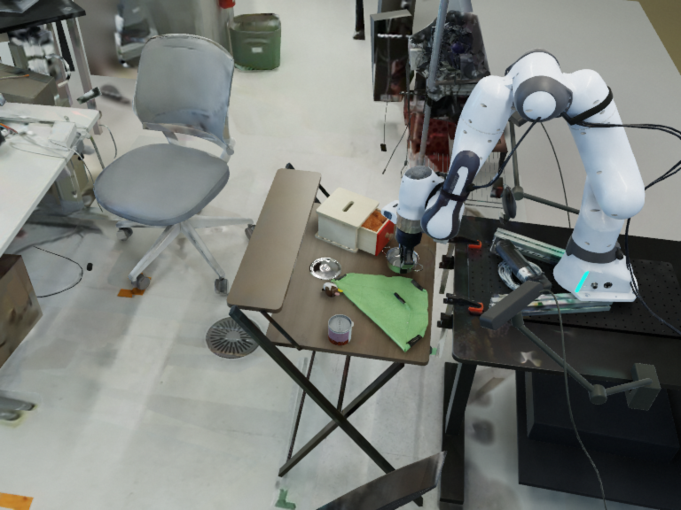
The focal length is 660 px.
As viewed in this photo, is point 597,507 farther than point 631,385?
Yes

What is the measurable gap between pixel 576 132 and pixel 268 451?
149.9 cm

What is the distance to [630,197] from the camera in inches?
59.69

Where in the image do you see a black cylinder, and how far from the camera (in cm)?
(513, 256), 187.6 cm

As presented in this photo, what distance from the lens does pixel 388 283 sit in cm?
197.2

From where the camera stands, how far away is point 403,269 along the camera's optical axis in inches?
76.66

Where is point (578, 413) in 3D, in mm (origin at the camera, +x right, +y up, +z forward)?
(787, -523, 2187)

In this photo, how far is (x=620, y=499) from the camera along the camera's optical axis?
207.5 centimetres

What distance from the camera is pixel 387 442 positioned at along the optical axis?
2380 mm

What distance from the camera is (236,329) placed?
2752 mm

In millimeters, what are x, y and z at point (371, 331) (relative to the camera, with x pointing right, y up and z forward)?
(87, -212, 1830)

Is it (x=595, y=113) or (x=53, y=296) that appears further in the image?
(x=53, y=296)

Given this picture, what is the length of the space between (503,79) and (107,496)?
1.787 meters

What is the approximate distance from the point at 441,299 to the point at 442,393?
1.684 ft

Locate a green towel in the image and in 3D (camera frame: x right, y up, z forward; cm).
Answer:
(395, 313), at (15.5, -16.7, 187.6)

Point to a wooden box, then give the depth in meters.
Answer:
(334, 219), 2.023 meters

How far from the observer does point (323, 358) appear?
2.659m

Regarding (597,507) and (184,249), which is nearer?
(597,507)

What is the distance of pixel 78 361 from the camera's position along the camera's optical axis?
259.5 centimetres

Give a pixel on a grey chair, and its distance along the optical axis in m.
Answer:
(152, 194), 2.639 m

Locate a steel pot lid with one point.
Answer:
(323, 266)

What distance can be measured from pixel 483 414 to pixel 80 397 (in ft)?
4.958
